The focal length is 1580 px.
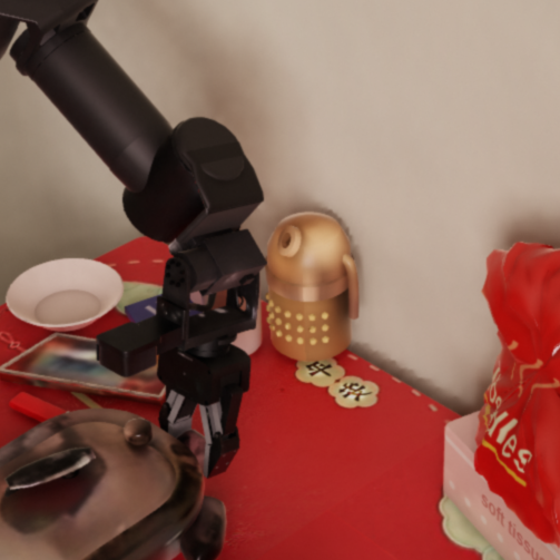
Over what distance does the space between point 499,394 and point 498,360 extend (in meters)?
0.057

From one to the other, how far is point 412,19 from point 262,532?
1.767 ft

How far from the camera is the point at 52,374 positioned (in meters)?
1.808

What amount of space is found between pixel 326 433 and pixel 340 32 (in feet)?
1.418

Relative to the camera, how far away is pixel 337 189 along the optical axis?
178.2 cm

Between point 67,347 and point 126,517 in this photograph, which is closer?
point 126,517

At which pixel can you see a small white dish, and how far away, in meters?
(35, 303), 1.939 meters

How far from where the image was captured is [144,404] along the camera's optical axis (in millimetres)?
1780

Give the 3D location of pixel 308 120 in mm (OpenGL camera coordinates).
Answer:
(32, 177, -1766)

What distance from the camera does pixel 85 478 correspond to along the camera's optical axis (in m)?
1.541

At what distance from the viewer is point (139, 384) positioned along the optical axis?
1.789 meters

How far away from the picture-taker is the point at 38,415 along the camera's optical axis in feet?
5.767

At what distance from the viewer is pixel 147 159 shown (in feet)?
5.064

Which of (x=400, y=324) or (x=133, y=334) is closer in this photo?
(x=133, y=334)

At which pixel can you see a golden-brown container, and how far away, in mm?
(308, 331), 1796 mm

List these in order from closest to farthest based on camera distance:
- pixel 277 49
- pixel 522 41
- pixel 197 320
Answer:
pixel 522 41
pixel 197 320
pixel 277 49

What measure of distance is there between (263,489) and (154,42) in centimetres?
58.5

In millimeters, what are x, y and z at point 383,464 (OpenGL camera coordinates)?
(110, -197, -1679)

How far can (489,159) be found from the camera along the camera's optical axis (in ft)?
5.179
